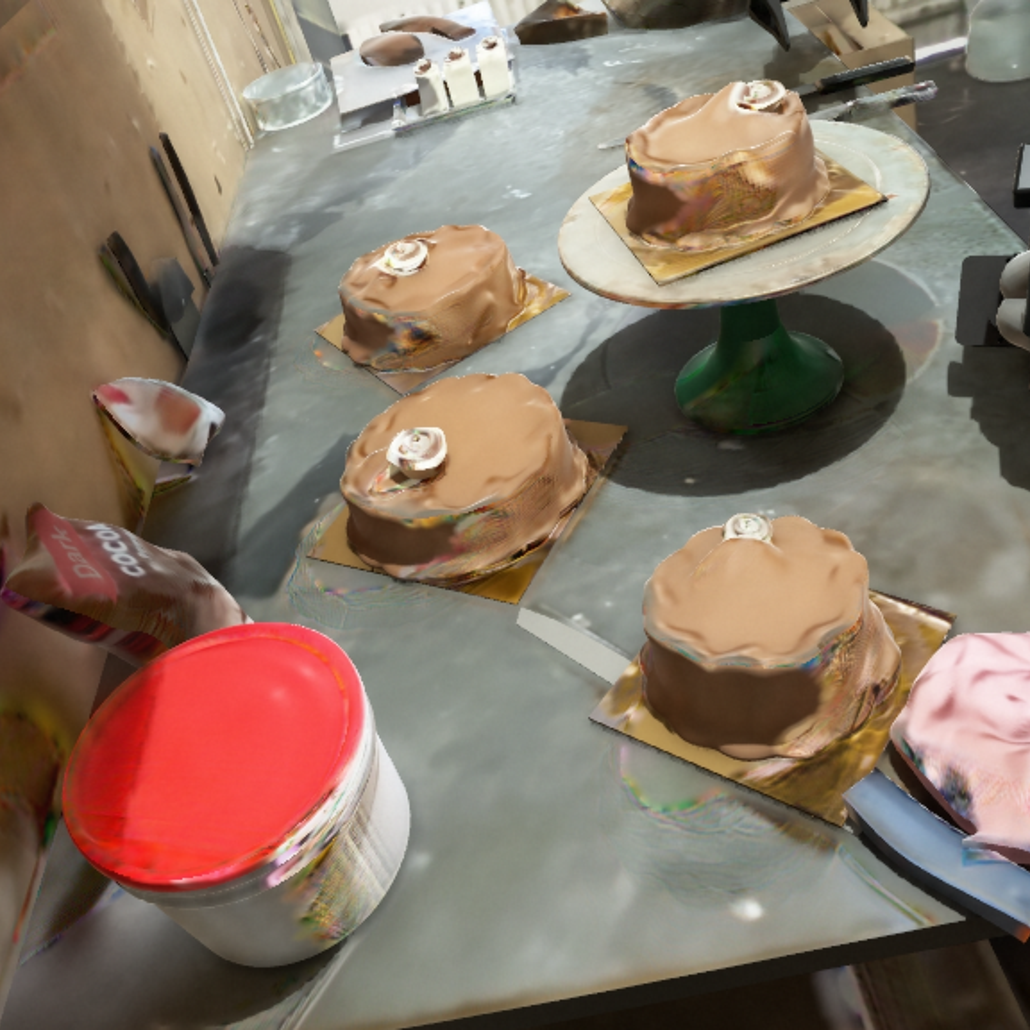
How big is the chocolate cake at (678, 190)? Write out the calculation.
True size ~ 16.4 cm
Edge pixels: (604, 219), (813, 140)
Size in pixels = sqrt((813 - 604)**2 + (219 - 140)**2) = 223 px
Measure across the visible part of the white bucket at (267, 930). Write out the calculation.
True size ~ 14.5 cm
Edge pixels: (194, 936), (402, 783)
Size in pixels = sqrt((402 - 194)**2 + (936 - 783)**2) = 258 px
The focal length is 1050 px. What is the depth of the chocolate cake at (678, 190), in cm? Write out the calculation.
Distance from the camera = focal length * true size / size in pixels = 1050 * 16.4 / 223 = 77.2 cm
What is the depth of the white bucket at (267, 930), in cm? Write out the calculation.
Distance from the camera = focal length * true size / size in pixels = 1050 * 14.5 / 258 = 59.0 cm
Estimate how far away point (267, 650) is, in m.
0.644
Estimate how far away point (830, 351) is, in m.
0.882
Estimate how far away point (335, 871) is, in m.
0.579
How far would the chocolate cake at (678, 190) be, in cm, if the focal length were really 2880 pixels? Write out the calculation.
Distance from the camera = focal length * true size / size in pixels = 2880 * 16.4 / 223 = 211.8 cm
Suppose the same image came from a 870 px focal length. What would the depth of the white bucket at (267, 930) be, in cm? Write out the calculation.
Distance from the camera = focal length * true size / size in pixels = 870 * 14.5 / 258 = 48.9 cm
